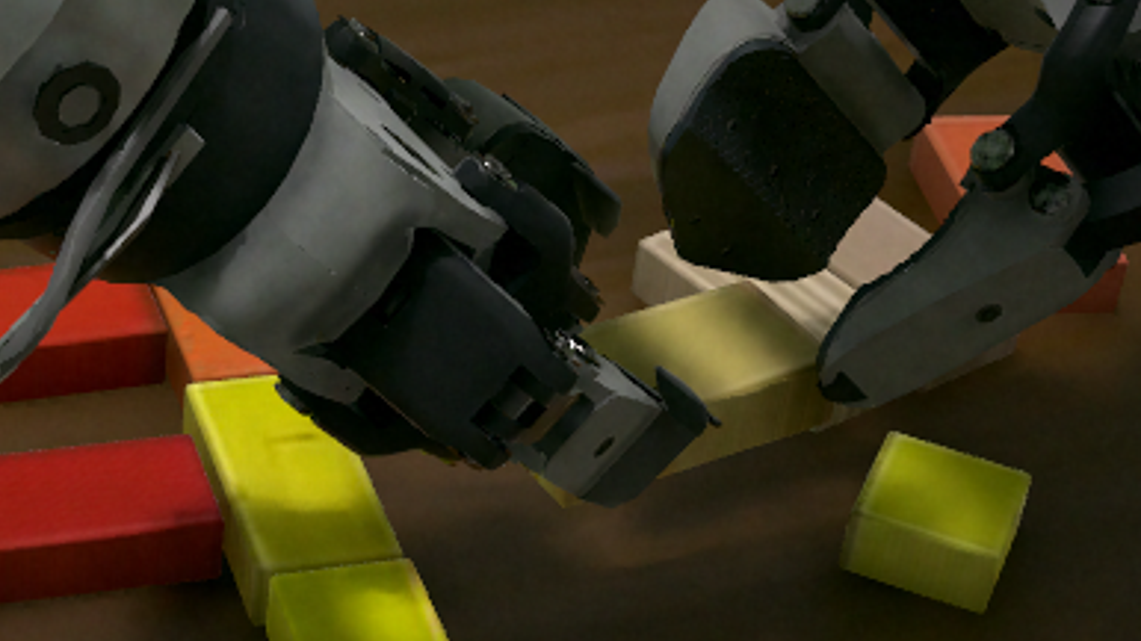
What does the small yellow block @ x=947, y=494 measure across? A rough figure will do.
About 3 centimetres across.
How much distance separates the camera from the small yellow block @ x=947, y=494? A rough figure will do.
60 centimetres or so.
